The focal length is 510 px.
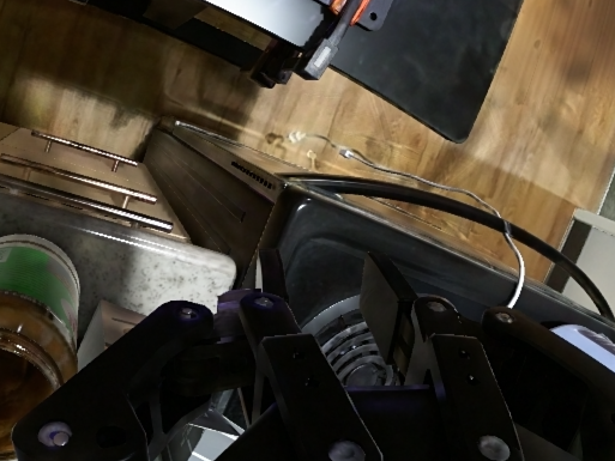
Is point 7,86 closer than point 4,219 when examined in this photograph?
No

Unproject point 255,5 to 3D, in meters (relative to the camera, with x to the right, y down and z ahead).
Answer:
(-0.039, -0.193, 0.405)

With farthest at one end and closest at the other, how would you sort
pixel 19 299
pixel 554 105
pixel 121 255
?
pixel 554 105 → pixel 121 255 → pixel 19 299

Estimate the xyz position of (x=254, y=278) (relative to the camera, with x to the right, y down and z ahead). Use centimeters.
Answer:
(-4.5, 4.1, 43.1)

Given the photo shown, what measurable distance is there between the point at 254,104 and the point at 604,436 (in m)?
1.294

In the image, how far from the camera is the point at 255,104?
1310mm

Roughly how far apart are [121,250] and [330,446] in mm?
381

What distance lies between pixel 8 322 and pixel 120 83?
1.043 meters

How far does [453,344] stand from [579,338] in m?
0.530

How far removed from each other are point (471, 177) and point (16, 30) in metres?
1.429

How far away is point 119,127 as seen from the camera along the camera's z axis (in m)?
1.185

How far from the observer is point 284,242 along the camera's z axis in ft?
1.360

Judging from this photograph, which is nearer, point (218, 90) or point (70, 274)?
point (70, 274)

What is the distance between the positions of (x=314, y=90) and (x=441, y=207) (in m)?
0.888

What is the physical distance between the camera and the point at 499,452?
73mm

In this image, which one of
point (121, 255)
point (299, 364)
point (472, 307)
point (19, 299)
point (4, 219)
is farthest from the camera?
point (472, 307)

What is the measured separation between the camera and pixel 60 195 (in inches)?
17.60

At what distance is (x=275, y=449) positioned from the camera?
0.079 metres

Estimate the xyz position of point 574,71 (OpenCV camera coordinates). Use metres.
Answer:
(1.047, -0.630, 1.739)

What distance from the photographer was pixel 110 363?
91 millimetres

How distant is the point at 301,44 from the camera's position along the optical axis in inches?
16.96

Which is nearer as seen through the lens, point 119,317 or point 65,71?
point 119,317

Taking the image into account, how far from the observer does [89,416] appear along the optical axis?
76 millimetres
